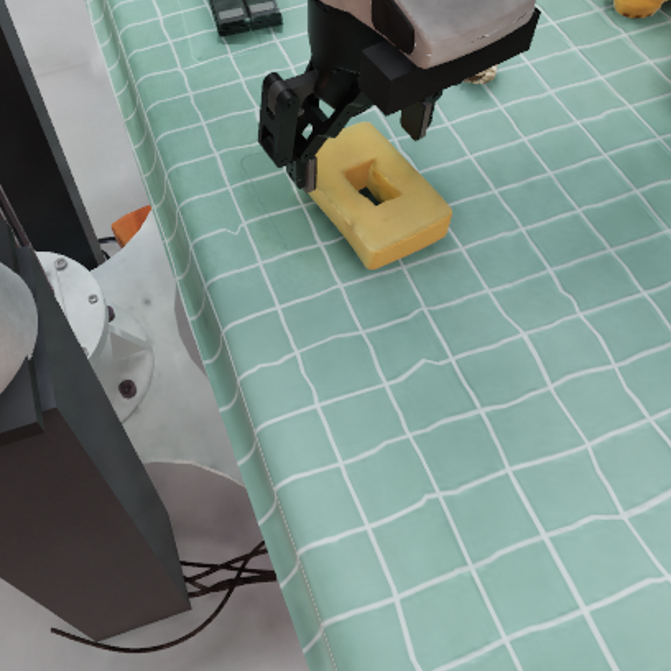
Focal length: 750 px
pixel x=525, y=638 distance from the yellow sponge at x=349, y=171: 0.31 metres
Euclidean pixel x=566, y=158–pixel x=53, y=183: 0.69 metres
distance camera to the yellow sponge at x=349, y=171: 0.55 metres
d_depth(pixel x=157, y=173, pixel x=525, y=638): 0.18 metres
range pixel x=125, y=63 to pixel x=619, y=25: 0.45 metres
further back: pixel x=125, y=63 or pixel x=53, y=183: pixel x=53, y=183
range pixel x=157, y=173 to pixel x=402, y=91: 0.32 metres
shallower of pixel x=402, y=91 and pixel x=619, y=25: pixel x=402, y=91
